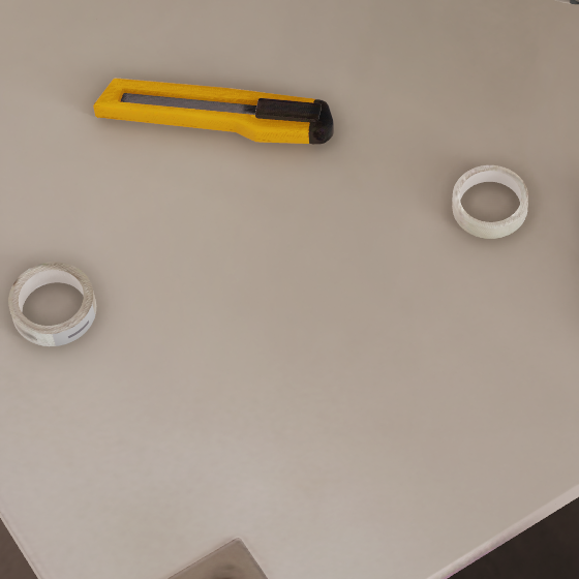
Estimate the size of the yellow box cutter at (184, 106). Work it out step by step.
True size: about 14.6 cm
Opposite edges: (99, 96), (333, 126)
Size in pixels = sqrt((333 - 99)^2 + (126 - 96)^2) = 236 px
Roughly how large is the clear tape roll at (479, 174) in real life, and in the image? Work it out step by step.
True size: about 4.5 cm
Opposite edges: (452, 202), (528, 202)
Size in pixels = 528 - 452 = 76 px
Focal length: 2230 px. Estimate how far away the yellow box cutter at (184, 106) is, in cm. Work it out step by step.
Distance = focal length * true size / size in pixels = 2230 * 14.6 / 236 = 138.0 cm
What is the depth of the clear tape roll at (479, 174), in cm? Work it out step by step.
Distance = focal length * true size / size in pixels = 2230 * 4.5 / 76 = 132.0 cm
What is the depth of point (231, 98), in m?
1.372
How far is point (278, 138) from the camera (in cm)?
136.4
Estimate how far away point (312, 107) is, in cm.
136.2
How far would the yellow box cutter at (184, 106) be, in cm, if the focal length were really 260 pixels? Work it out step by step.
Distance = focal length * true size / size in pixels = 260 * 14.6 / 236 = 16.1 cm
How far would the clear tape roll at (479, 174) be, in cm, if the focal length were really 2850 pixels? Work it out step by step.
Distance = focal length * true size / size in pixels = 2850 * 4.5 / 76 = 168.8 cm
